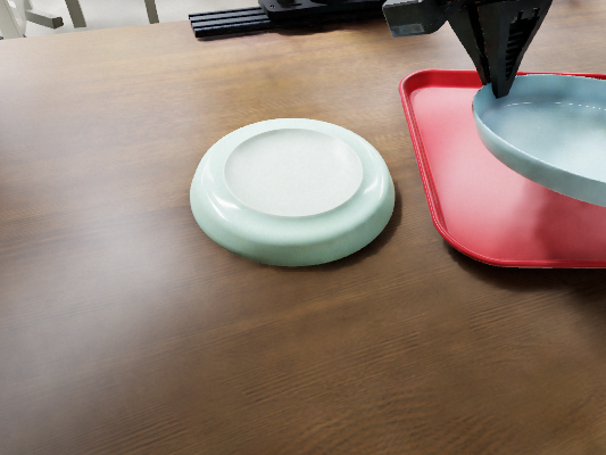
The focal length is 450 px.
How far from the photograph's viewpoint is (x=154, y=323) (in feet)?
1.02

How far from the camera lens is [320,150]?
1.355ft

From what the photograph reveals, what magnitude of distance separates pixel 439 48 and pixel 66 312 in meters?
0.55

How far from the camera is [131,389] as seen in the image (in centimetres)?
28.0

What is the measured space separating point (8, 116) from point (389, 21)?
0.41 meters

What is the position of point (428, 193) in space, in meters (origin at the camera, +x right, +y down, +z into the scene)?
(0.107, -0.029, 0.379)

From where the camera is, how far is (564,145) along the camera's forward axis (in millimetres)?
319

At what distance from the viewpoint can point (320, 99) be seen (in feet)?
1.70

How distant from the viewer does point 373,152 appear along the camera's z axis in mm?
412

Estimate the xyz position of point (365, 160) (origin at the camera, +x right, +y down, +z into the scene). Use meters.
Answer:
(0.057, -0.060, 0.403)

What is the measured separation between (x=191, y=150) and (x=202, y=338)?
212 millimetres

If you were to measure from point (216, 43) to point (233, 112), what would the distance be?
0.17 metres

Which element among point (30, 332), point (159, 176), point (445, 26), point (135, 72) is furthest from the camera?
point (445, 26)

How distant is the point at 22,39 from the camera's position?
1.996 ft

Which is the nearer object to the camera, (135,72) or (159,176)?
(159,176)

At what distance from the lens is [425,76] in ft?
1.74

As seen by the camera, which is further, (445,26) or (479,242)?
(445,26)

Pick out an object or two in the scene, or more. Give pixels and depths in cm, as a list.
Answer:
- light blue plate (580, 148): 31.6 cm
- light green plate (305, 221): 35.0 cm
